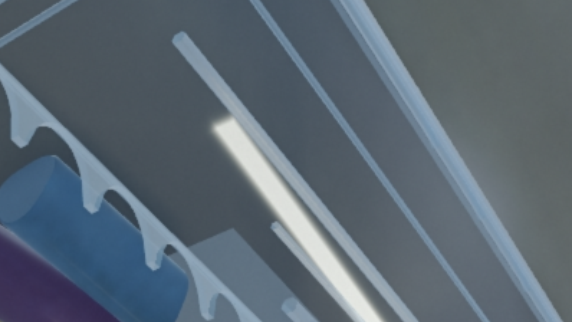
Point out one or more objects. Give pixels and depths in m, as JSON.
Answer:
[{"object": "blue cap", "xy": [121, 266], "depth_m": 0.118}]

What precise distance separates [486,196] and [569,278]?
28 millimetres

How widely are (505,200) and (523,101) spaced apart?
20mm

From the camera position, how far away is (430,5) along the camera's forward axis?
0.11m

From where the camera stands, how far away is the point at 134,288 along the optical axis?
0.12 m

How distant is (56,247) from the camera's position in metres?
0.11

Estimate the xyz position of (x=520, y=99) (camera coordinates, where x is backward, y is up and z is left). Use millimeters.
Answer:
(-120, 9, -33)

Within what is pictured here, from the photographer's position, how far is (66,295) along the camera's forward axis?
12.3 cm

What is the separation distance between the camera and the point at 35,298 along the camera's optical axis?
0.12 m

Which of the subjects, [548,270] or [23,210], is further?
[548,270]

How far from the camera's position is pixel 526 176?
0.427ft

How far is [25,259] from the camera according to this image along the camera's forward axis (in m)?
0.12

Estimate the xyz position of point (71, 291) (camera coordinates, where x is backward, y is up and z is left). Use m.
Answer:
(-0.124, -0.020, 0.033)

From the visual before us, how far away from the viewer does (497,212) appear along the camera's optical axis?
0.443 feet
